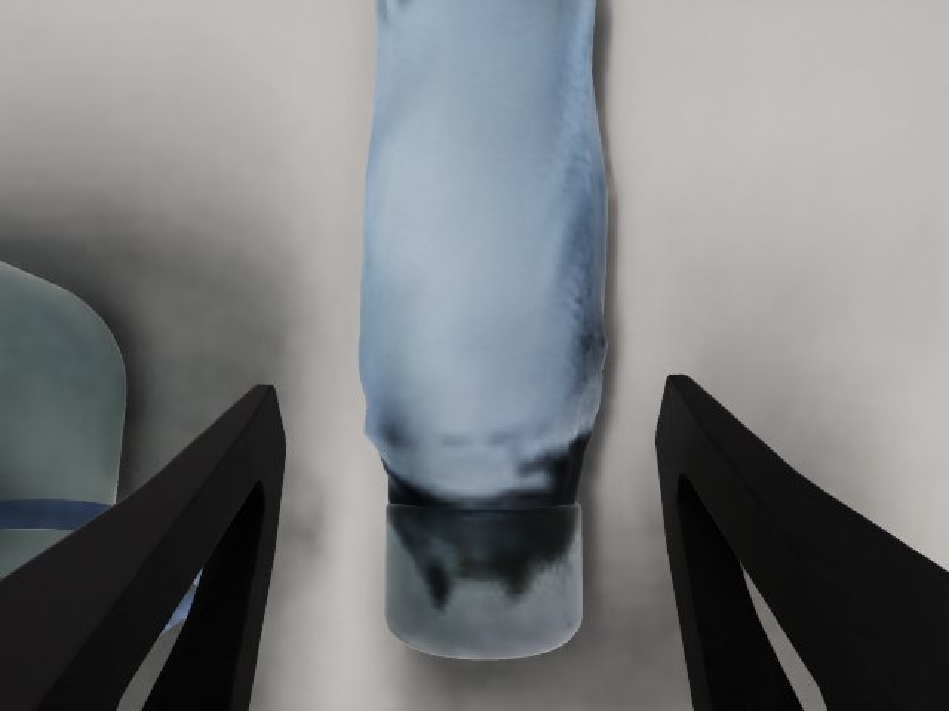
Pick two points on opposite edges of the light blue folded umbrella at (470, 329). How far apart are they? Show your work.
Actual size ≈ 5.5 cm
Edges: (360, 329), (604, 329)
Size in the image = 604 - 360 = 244 px
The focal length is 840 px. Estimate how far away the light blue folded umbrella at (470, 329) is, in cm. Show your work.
Depth = focal length * actual size / size in the image = 840 * 5.5 / 244 = 18.9 cm
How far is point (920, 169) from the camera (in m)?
0.224
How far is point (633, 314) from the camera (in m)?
0.225
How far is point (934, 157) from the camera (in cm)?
22.4
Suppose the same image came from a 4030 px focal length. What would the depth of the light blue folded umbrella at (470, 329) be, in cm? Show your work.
Depth = focal length * actual size / size in the image = 4030 * 5.5 / 244 = 90.8 cm
